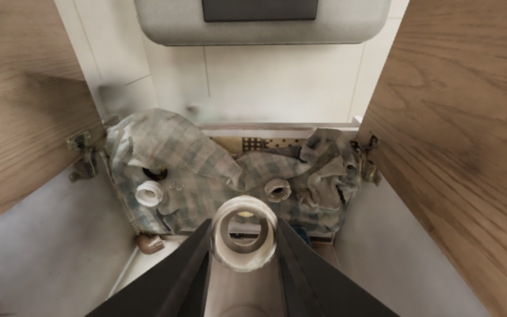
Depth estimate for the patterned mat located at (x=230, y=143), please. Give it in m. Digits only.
0.409
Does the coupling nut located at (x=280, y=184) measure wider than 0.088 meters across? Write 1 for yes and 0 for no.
0
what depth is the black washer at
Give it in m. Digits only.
0.423
